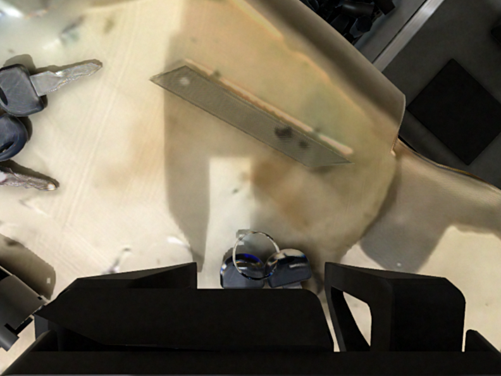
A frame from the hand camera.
| gripper-frame in-plane fingertip move to the flat strip at (x=212, y=102) | 24 millimetres left / 87 millimetres up |
| left or right from the gripper to point (x=402, y=31) | right |
| Up/down to aim the fingers at point (x=402, y=31) (camera frame) | up |
